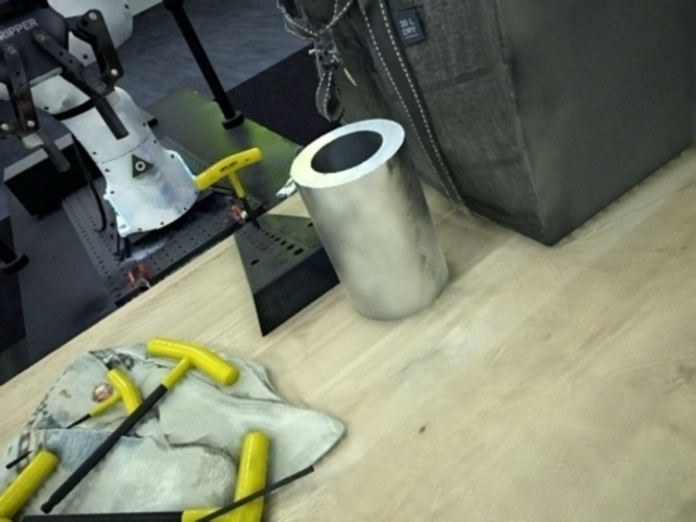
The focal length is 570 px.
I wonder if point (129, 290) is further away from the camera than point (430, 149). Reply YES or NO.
YES

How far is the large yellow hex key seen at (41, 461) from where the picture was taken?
Looks like 501 mm.

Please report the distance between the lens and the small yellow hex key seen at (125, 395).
544 mm.

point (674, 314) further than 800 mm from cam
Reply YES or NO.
NO

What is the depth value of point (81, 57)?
It's roughly 880 mm from the lens.

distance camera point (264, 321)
Around 564 mm.

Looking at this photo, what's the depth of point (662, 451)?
Around 355 mm.

